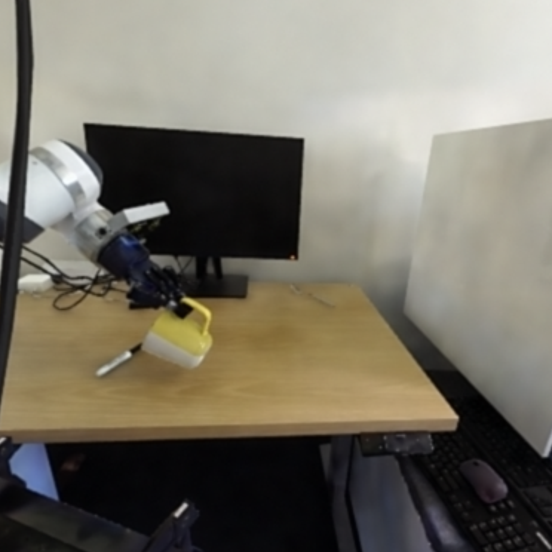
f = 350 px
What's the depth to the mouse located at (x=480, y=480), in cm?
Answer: 64.0 cm
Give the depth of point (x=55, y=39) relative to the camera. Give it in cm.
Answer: 112.0 cm
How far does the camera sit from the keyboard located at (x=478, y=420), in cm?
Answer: 83.9 cm
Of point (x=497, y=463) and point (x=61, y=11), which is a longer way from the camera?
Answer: point (x=61, y=11)
